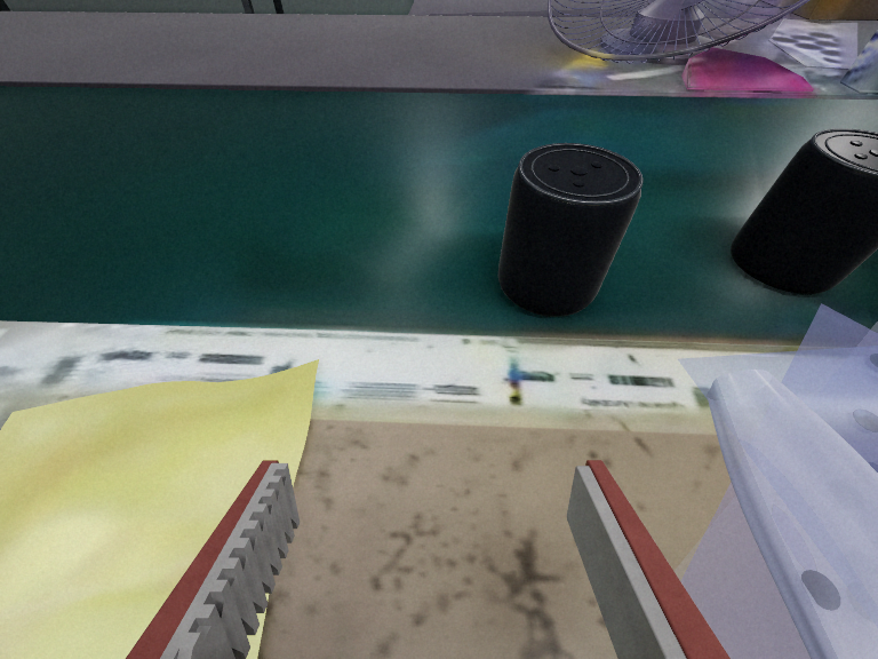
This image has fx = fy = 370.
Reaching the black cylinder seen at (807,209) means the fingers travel 228 millimeters to the right, 53 millimeters up and 168 millimeters forward.
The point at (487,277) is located 200 millimeters from the end effector's fingertips.
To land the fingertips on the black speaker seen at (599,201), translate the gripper 81 millimeters to the right, 61 millimeters up and 122 millimeters forward.
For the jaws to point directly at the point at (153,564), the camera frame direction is down.
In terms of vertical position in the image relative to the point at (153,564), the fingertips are further up.
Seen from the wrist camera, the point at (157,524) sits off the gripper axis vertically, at 65 millimeters down.
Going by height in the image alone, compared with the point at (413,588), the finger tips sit higher.
